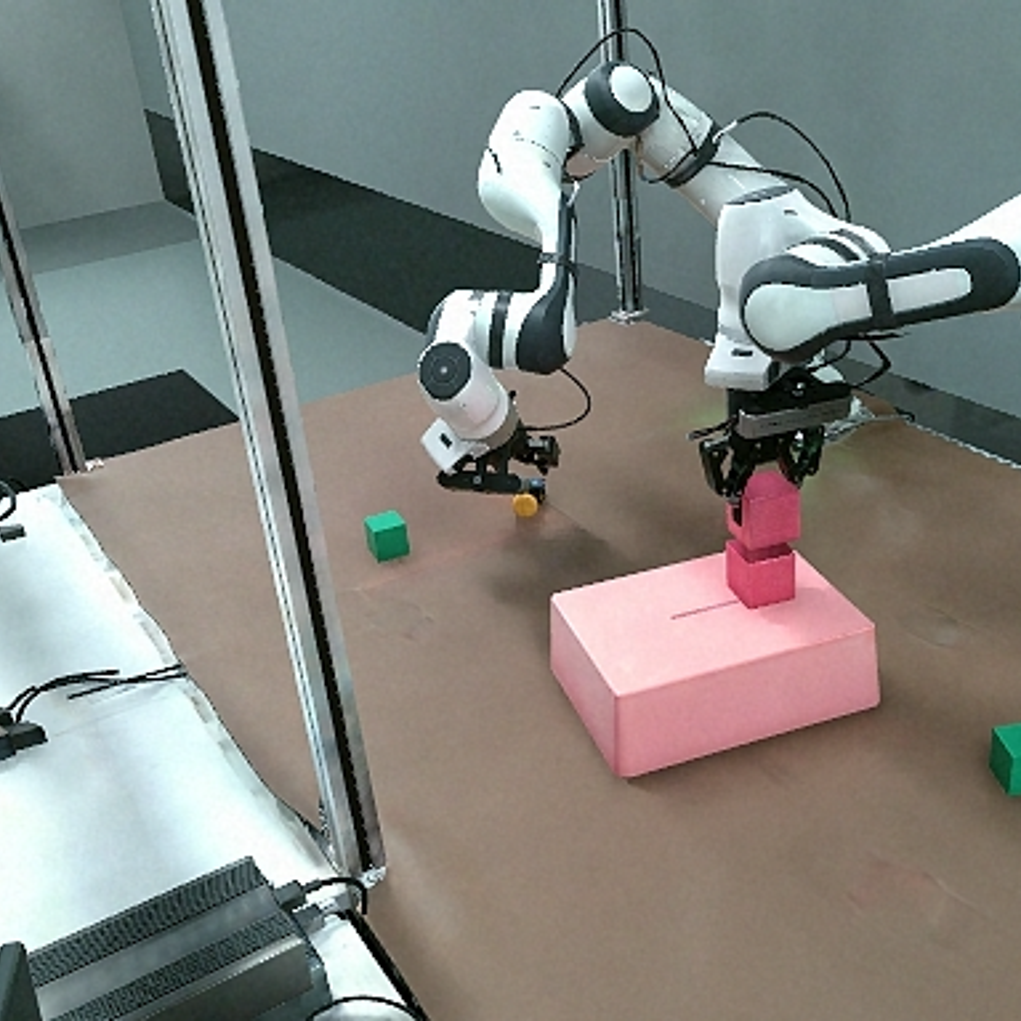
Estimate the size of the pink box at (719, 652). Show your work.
Real size ≈ 34.7 cm
Edge pixels: (566, 691), (866, 616)
Apparent size = √((866 - 566)² + (691 - 616)²) = 309 px
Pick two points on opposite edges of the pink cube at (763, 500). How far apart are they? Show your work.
Real size ≈ 8.4 cm
Edge pixels: (763, 473), (763, 547)
Apparent size = 547 - 473 = 74 px
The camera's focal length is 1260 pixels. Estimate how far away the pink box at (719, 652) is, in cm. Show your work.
Depth = focal length · real size / apparent size = 1260 · 34.7 / 309 = 141.5 cm
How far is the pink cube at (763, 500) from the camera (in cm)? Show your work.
Depth = focal length · real size / apparent size = 1260 · 8.4 / 74 = 143.0 cm
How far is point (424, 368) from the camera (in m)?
1.533
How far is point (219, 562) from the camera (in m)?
1.847
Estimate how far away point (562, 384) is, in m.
2.366
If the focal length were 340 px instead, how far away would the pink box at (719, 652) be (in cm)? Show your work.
Depth = focal length · real size / apparent size = 340 · 34.7 / 309 = 38.2 cm
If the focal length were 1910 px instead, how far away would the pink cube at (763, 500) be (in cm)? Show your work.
Depth = focal length · real size / apparent size = 1910 · 8.4 / 74 = 216.8 cm
